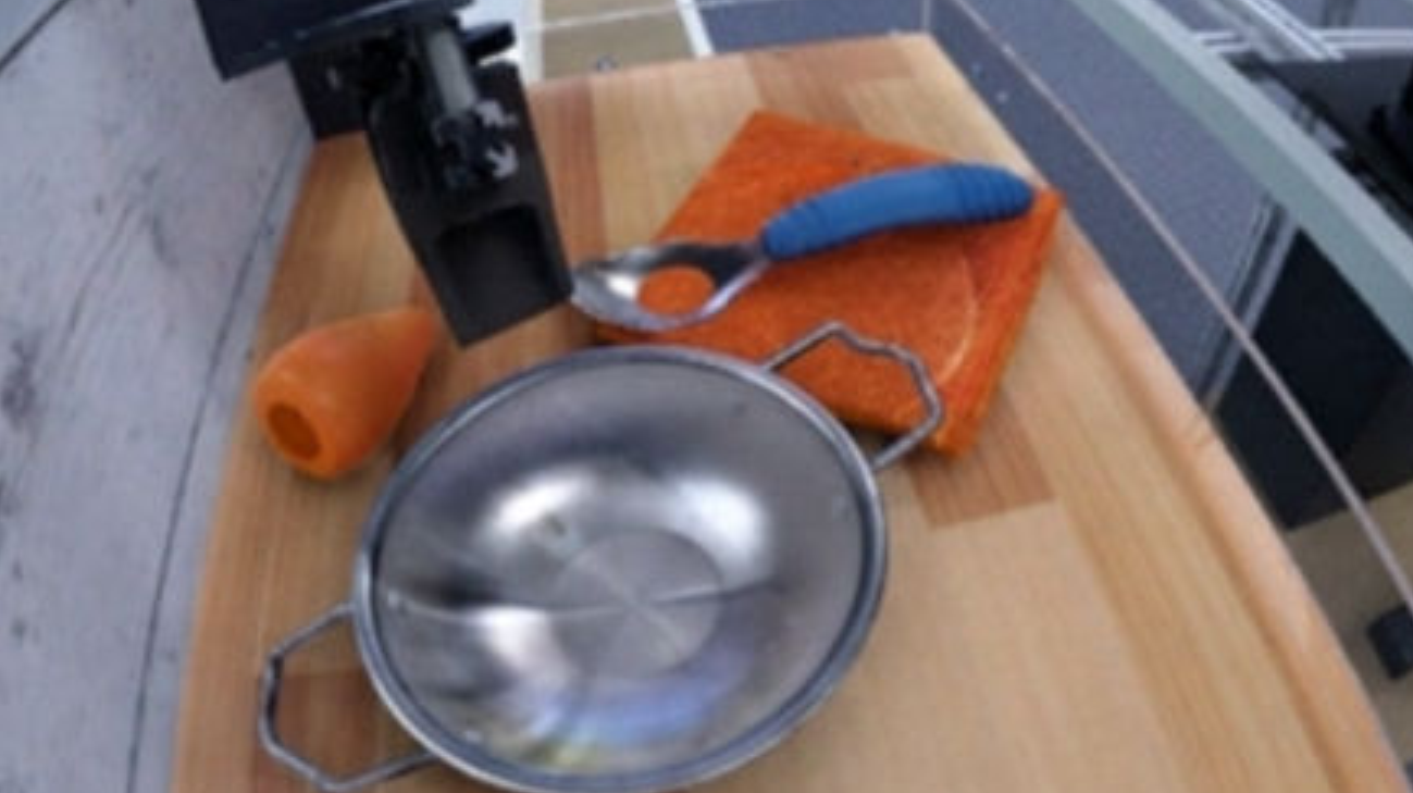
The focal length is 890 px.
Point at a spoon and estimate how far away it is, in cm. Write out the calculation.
Location: (817, 220)
Edges: (581, 309), (1023, 179)
Apparent size = sqrt((1023 - 581)**2 + (309 - 179)**2) = 461 px
True size ~ 12.5 cm
Distance from the camera = focal length * true size / apparent size = 890 * 12.5 / 461 = 24.1 cm
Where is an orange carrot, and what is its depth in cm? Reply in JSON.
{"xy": [314, 422], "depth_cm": 18.2}
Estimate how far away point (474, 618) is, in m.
0.167
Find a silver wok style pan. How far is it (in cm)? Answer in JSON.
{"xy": [510, 595], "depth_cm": 17.5}
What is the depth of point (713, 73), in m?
0.330
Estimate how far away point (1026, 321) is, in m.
0.227
